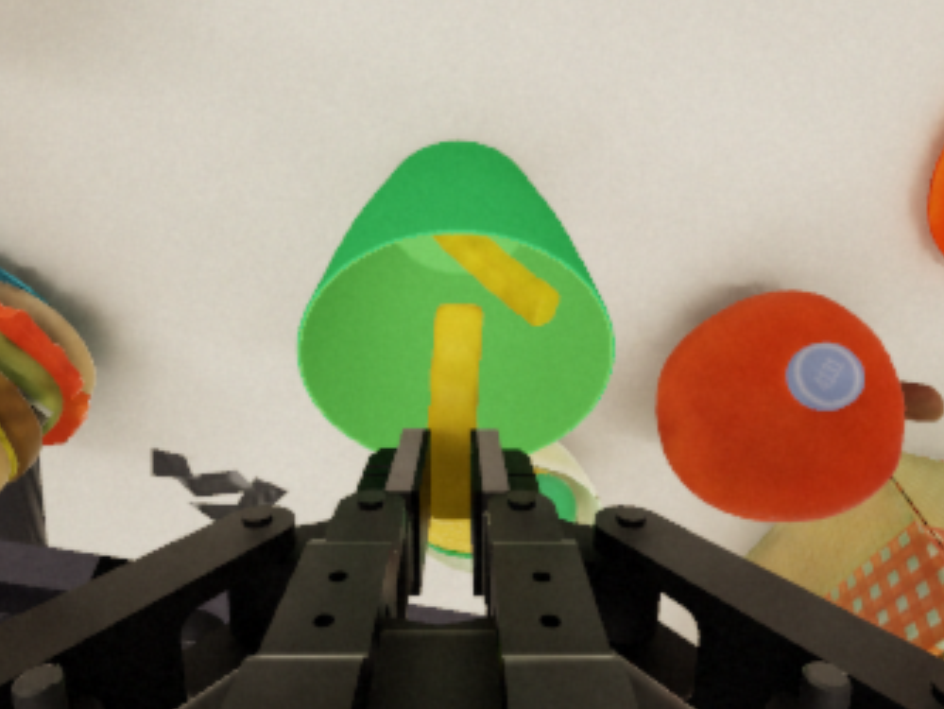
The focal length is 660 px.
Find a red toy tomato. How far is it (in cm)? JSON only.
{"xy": [775, 375], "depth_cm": 20.2}
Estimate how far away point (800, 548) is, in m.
0.311
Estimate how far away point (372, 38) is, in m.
0.188
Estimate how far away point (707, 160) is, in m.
0.213
